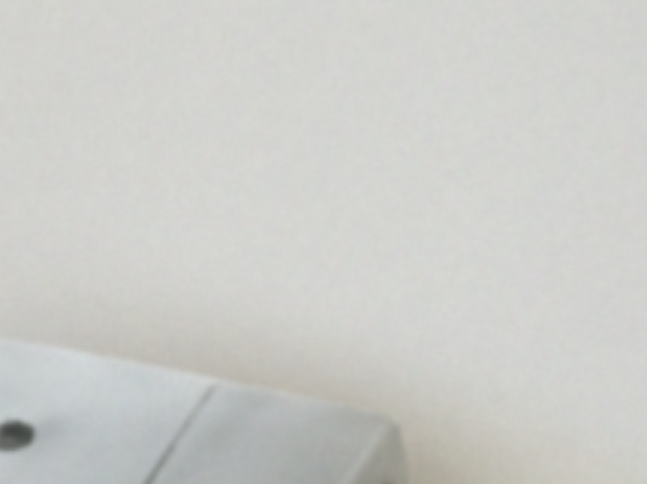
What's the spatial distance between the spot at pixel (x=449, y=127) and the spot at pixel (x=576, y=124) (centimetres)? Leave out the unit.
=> 1.4
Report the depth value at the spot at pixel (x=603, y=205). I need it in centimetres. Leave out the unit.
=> 57.6
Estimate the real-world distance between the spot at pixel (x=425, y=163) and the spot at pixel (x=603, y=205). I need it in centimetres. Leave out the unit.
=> 2.1
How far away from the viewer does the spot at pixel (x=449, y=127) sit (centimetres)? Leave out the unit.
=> 58.9
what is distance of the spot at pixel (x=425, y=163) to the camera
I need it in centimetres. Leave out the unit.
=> 58.4
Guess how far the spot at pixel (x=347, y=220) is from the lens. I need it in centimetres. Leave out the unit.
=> 57.8
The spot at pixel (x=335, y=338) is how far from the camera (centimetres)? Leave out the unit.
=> 56.3
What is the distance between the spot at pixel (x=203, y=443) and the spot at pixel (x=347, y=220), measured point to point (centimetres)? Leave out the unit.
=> 6.1
